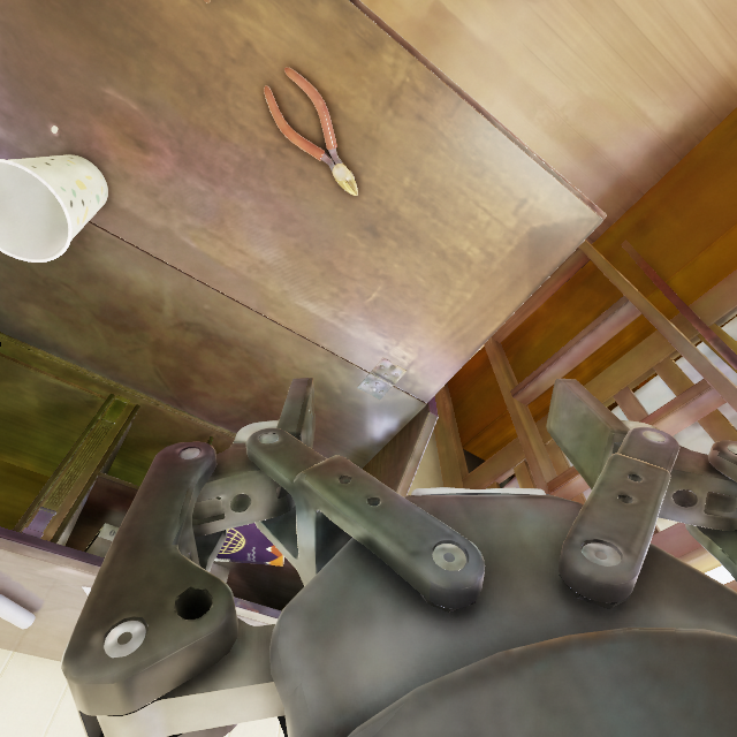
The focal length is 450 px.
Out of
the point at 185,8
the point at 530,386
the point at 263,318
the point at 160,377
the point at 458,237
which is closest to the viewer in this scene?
the point at 185,8

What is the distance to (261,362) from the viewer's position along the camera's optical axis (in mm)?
628

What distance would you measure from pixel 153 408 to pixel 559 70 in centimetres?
119.7

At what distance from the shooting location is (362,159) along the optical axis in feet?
1.561

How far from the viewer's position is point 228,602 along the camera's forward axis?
0.232ft

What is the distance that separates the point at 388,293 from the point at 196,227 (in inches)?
9.41

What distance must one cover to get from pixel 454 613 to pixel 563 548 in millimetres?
22

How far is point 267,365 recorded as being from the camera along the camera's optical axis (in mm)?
631

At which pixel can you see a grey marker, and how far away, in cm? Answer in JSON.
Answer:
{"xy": [20, 621], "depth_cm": 51.8}

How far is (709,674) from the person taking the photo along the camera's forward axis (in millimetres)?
38

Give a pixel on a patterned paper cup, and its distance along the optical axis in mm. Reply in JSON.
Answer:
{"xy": [48, 219], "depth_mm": 466}

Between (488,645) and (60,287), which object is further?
(60,287)

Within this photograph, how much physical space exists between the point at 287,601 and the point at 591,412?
76.2cm

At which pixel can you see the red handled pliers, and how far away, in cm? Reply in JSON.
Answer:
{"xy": [328, 133], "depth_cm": 45.2}

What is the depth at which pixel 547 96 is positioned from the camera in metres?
1.132

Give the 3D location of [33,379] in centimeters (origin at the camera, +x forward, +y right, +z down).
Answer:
(63.6, -47.5, 1.6)

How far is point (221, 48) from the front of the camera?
0.419 meters

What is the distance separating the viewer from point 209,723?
0.227ft

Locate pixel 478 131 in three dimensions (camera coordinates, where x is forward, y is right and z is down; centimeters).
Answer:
(46.2, 11.4, -24.4)

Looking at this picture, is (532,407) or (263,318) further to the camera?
(532,407)
